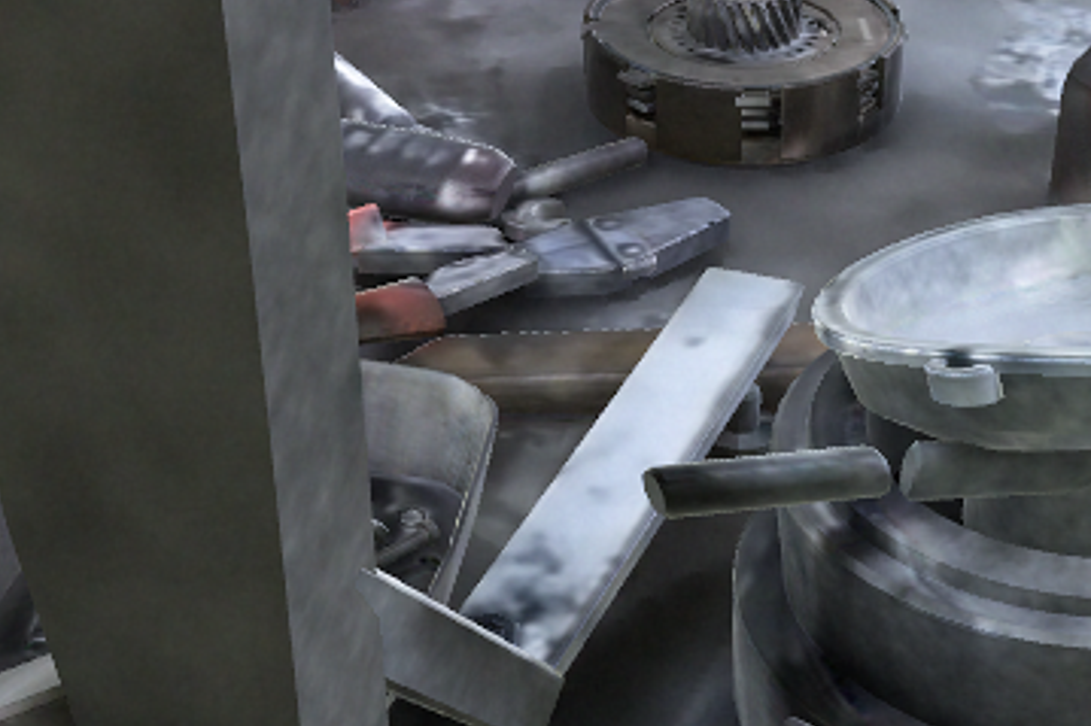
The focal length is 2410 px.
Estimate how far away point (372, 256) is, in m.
0.81
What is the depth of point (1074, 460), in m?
0.58
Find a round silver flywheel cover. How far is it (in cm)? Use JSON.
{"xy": [907, 308], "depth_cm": 63.8}
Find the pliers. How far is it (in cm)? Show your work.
Pixel: (697, 226)
Opposite edges: (385, 273), (714, 247)
Span in the image = sqrt((714 - 385)**2 + (273 - 247)**2) = 330 px
True span ~ 11.4 cm
Distance = focal length * true span / span in the image = 2410 * 11.4 / 330 = 83.3 cm
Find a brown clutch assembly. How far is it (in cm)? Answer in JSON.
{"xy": [709, 138], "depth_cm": 90.0}
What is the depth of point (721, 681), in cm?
66.0
